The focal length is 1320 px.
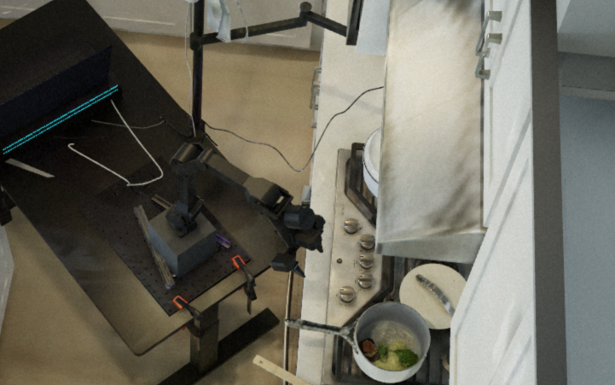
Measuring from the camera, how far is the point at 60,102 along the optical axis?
4.005 metres

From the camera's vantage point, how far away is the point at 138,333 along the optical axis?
3765 millimetres

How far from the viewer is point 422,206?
283.9 cm

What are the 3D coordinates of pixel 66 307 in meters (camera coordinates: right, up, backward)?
(-0.850, -0.406, -4.634)

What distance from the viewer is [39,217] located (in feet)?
12.899

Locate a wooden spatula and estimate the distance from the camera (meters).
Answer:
(286, 376), 3.539 meters

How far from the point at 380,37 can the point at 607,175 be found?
52.77 inches

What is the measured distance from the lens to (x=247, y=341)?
452.8 centimetres

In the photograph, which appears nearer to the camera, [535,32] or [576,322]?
[576,322]

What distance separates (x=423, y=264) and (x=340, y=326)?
311 millimetres

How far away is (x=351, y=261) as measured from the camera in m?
3.735

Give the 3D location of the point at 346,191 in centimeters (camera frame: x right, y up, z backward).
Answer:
(11.5, 0.3, -385.7)

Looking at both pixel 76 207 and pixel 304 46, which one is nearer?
pixel 76 207

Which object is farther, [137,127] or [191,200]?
[137,127]

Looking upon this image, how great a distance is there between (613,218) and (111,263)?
79.79 inches

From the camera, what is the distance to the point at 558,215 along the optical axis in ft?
6.892

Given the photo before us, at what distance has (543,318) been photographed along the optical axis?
2.006 metres

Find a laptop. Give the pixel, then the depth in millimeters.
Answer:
(40, 101), 3888 millimeters

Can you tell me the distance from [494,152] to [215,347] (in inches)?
72.84

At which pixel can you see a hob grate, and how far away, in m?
(363,200), 3.799 m

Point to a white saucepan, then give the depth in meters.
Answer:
(382, 318), 3.589 meters
